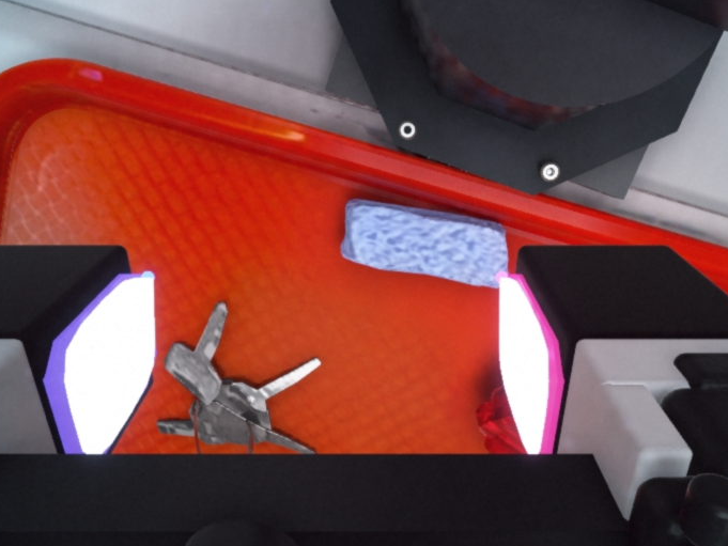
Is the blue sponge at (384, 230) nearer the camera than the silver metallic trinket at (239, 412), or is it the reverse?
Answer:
the blue sponge
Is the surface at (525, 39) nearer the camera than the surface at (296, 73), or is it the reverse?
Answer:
the surface at (525, 39)
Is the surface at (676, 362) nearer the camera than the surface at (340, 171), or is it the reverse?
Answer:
the surface at (676, 362)
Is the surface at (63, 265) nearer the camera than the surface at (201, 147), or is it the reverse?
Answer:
the surface at (63, 265)
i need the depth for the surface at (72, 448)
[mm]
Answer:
around 77 mm
